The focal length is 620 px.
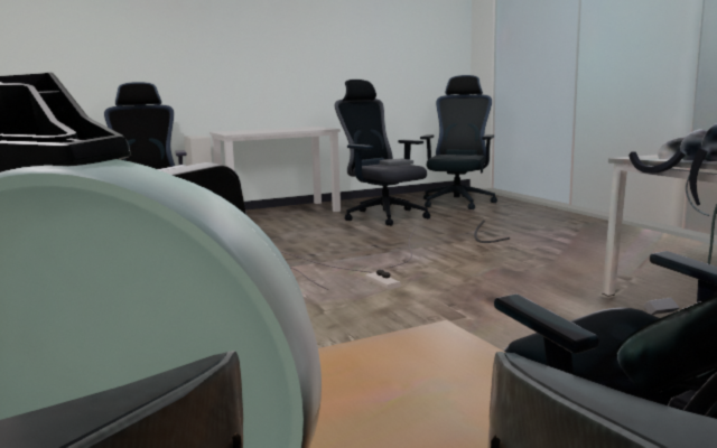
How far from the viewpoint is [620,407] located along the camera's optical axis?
5.4 centimetres

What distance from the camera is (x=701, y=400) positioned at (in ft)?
3.568

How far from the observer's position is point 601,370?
1.400 meters

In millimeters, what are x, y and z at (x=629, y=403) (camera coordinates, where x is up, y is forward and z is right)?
(-16, 55, 24)

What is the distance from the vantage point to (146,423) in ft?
0.161

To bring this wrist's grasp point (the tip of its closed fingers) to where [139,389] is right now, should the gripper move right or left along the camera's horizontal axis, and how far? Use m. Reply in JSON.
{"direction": "left", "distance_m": 0.022}

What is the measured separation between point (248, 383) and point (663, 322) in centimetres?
130.6

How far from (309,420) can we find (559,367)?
4.013 ft

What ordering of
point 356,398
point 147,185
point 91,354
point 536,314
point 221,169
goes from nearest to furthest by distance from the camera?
point 147,185 → point 91,354 → point 221,169 → point 356,398 → point 536,314

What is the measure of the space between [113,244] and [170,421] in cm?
8.1

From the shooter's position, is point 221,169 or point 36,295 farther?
point 221,169

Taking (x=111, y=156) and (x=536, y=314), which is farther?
(x=536, y=314)

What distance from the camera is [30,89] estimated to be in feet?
0.537

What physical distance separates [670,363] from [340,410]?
2.814ft

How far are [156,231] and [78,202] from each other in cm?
1.7

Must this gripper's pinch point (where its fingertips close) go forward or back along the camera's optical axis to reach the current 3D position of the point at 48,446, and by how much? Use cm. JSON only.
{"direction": "back", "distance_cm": 4.6}

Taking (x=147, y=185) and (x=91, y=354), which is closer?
(x=147, y=185)

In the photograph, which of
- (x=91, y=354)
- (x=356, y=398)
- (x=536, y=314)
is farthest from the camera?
(x=536, y=314)

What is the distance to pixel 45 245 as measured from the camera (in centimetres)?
13.0

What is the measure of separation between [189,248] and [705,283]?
169.6 centimetres

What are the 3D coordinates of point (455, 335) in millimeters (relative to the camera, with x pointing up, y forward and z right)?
(-156, 871, 136)

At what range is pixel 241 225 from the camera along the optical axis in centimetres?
12.1

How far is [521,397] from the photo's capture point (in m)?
0.067

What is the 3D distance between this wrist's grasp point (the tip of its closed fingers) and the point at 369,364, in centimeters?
71.7

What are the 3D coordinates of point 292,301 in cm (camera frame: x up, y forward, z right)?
(-1.5, 12.1, -1.3)

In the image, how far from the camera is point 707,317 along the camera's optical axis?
1155 mm

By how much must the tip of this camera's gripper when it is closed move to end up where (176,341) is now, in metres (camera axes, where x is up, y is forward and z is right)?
(-0.001, 0.045, -0.039)
